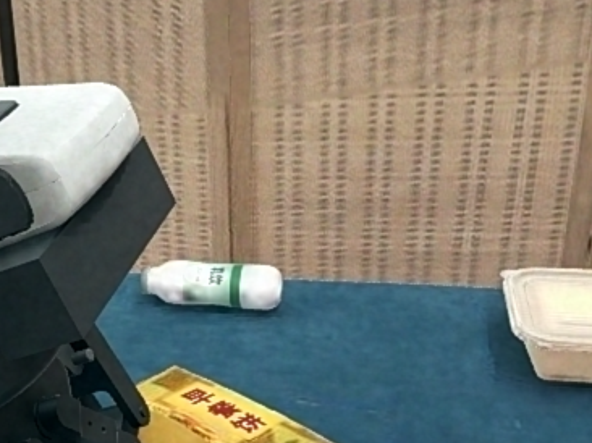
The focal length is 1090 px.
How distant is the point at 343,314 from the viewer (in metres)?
0.960

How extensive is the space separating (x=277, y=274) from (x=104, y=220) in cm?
64.2

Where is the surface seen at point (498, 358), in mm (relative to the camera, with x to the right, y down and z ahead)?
(167, 113, 896)

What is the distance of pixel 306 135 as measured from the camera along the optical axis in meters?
1.507

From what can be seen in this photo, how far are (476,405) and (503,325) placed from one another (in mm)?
129

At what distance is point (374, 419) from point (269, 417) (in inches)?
4.15

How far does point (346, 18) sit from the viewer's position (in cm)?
141.3

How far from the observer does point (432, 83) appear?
1388mm

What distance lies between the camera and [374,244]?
4.981 ft

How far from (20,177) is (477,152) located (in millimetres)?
1152

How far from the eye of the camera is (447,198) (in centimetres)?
143.6

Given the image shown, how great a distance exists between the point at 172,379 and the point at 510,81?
2.332 ft

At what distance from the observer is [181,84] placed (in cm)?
155.8

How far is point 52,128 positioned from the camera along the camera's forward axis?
295 millimetres

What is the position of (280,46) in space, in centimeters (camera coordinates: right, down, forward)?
(-2.1, -23.3, 147.5)

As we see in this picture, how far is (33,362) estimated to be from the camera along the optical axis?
33.2 centimetres

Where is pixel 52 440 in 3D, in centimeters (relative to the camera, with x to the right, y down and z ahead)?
(-8.5, 7.6, 37.1)
